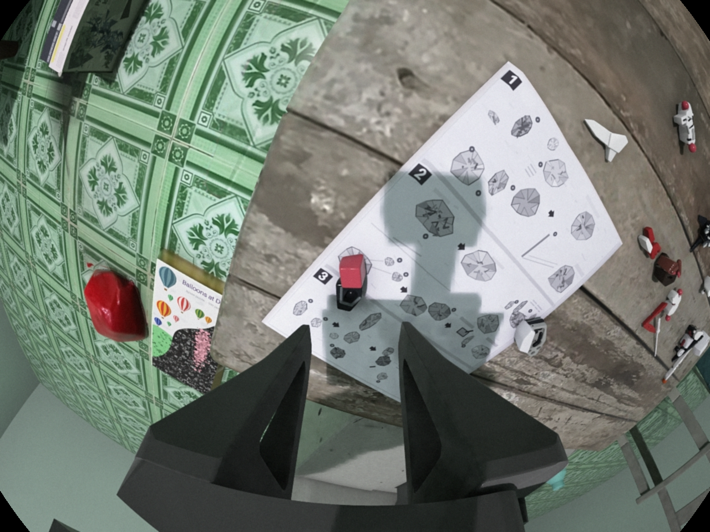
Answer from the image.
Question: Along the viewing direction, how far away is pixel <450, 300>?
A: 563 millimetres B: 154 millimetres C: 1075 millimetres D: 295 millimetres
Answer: B

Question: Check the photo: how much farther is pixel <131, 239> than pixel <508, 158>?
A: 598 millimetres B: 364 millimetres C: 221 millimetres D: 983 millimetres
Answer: B

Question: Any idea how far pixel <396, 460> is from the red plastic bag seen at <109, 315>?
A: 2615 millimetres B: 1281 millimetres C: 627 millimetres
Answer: C

